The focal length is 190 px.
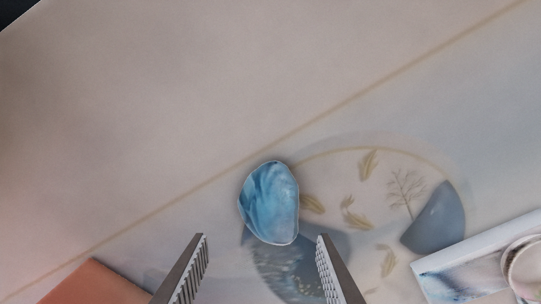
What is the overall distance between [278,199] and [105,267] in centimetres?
22.1

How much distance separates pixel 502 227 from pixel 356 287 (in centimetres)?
22.5

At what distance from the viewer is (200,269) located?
0.388ft

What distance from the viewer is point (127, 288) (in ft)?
0.689

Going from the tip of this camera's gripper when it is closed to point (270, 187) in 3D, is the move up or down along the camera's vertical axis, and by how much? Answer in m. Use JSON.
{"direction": "up", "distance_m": 0.037}

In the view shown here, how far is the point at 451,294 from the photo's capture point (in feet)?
0.679

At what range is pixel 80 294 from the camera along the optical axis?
181mm

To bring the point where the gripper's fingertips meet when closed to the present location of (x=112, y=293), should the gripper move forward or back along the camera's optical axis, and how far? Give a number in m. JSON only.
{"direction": "forward", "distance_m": 0.057}

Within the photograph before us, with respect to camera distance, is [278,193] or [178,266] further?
[278,193]

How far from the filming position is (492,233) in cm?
19.6

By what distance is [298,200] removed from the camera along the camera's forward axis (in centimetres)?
15.0

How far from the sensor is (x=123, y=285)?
0.210m

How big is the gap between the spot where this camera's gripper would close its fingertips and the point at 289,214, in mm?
27

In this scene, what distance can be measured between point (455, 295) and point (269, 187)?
249mm

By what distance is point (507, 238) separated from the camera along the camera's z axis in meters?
0.186

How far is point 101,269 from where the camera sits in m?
0.206

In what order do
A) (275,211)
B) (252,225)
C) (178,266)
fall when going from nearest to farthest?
(178,266) → (275,211) → (252,225)

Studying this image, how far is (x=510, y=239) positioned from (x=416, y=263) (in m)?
0.088

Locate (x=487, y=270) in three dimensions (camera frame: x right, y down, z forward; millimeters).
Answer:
(227, 124, 197)

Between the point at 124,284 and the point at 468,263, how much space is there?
371 mm

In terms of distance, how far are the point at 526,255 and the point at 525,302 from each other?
7.9cm

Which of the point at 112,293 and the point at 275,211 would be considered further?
the point at 112,293

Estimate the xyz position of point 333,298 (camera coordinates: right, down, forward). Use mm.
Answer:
(32, 75, 96)

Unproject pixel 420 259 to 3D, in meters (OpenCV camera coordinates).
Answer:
(0.167, 0.120, 0.209)

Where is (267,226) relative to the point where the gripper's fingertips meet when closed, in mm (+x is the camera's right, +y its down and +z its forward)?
(4, -5, 11)

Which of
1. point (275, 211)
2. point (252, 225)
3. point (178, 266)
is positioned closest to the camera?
point (178, 266)

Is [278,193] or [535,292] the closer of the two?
[278,193]
